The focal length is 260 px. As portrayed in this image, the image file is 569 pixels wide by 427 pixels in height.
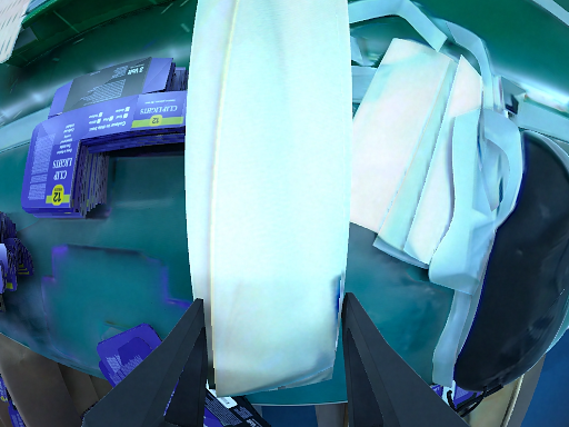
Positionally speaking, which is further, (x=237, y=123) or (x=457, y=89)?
(x=457, y=89)

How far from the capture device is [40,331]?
0.220 m

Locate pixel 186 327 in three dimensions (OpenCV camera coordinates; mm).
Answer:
(-37, 42, 87)

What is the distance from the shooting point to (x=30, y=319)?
220mm

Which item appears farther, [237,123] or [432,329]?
[432,329]

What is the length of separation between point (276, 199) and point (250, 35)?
0.076m

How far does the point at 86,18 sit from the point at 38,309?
392 millimetres

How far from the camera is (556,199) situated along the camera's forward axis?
0.152 m

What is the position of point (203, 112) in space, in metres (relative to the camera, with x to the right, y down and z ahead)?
(-0.035, -0.044, 0.105)

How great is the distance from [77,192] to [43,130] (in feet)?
0.315

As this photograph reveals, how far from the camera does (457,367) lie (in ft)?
0.604

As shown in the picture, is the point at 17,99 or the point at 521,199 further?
the point at 17,99

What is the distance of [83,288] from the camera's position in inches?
8.71

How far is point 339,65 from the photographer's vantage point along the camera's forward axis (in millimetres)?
103

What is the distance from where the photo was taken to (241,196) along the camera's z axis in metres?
0.098

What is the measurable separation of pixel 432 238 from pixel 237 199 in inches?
7.02

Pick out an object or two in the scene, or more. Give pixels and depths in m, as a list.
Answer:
- flat purple box (76,100): 0.183 m
- folded white strip (265,194): 0.098 m

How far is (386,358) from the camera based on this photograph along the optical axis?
70 mm
